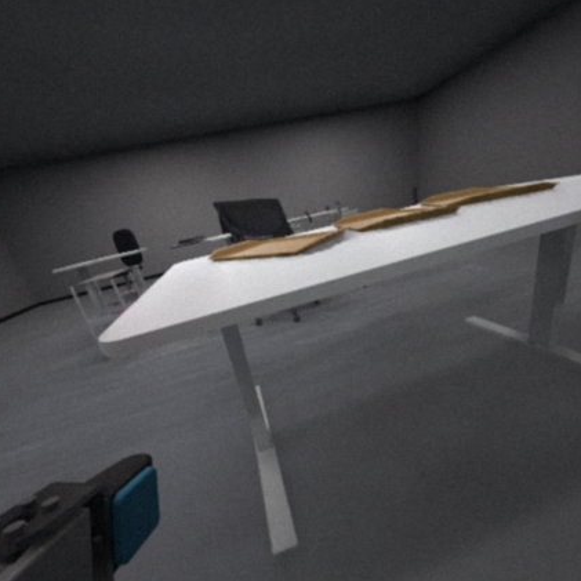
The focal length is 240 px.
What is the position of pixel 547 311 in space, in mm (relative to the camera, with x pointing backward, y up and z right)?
(-1134, -83, 1063)

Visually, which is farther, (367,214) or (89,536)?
(367,214)

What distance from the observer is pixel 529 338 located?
1228mm

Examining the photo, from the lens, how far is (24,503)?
6.1 cm

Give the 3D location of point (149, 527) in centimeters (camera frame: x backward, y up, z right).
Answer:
(-8.3, -8.5, -5.2)

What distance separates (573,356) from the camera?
1102 millimetres

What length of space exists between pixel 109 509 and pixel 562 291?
1531mm

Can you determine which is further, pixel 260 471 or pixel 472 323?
pixel 472 323

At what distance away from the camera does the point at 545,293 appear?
3.681 ft

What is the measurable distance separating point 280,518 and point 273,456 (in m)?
0.190

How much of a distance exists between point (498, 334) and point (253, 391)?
1303 mm

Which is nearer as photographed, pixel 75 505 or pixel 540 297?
pixel 75 505

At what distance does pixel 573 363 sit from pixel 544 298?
0.898ft

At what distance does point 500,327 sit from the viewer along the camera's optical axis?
137.6cm

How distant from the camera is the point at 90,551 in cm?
6.5

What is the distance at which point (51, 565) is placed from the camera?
5.4 cm

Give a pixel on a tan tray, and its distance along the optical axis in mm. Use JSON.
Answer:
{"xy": [250, 247], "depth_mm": 956}

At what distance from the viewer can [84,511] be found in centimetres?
6.5
